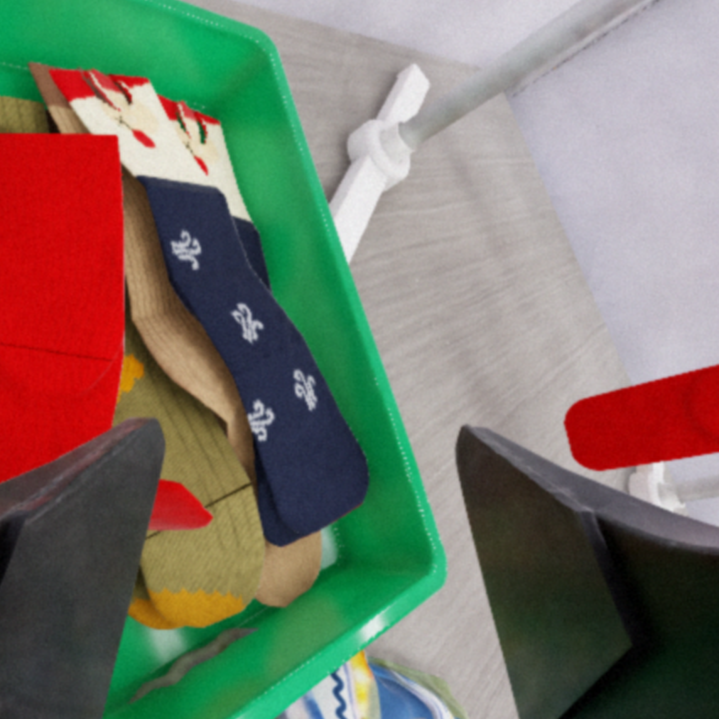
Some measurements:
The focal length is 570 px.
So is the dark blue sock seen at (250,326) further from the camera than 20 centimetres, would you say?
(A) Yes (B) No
A
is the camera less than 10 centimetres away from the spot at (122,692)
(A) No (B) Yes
A
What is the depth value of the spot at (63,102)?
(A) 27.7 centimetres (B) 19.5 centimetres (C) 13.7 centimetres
A
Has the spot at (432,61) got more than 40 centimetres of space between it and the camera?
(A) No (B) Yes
B
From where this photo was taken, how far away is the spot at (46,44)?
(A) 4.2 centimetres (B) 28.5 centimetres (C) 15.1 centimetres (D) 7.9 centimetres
B
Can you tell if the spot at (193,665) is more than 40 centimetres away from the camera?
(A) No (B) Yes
A
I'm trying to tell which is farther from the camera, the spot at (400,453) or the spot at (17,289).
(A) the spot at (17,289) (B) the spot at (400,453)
B
